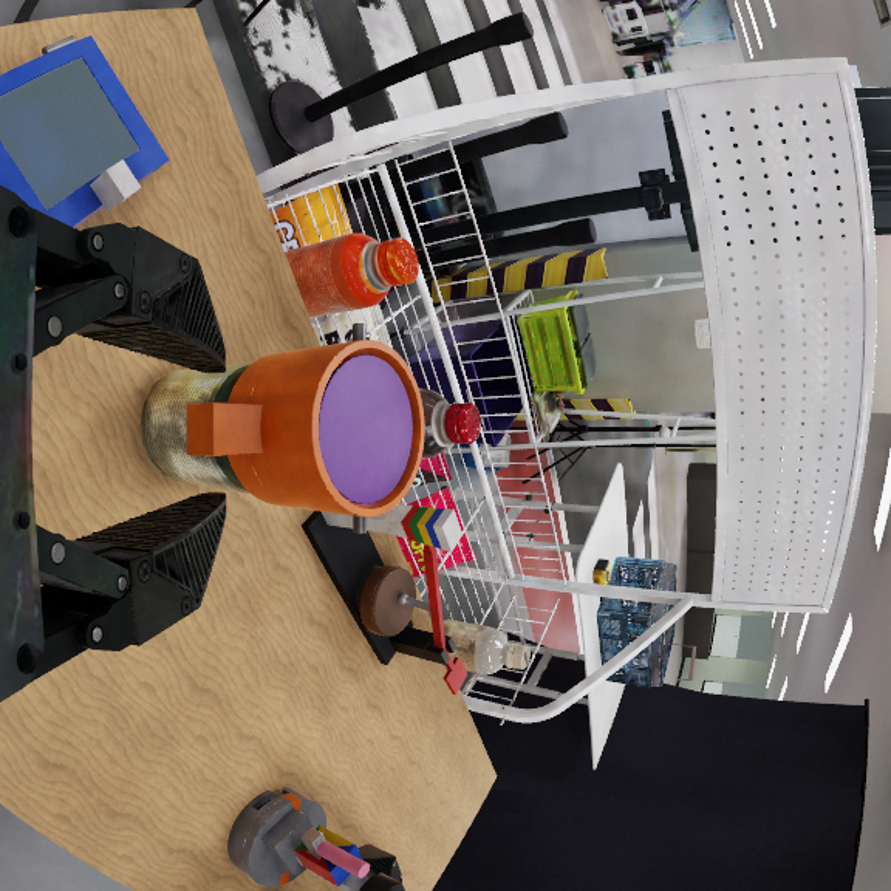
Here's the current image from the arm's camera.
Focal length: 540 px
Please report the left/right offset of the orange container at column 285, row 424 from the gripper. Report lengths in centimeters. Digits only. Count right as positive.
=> 2.4
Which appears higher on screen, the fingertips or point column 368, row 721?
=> the fingertips
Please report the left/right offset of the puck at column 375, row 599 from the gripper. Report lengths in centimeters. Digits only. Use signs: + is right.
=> 2.3
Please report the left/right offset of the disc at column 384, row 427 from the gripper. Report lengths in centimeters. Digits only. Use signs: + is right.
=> 5.8
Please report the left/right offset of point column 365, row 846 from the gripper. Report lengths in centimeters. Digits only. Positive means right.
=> 2.2
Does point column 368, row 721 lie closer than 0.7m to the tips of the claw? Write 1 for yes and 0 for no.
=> 1
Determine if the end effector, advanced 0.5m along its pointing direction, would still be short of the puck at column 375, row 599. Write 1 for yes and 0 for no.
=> 0
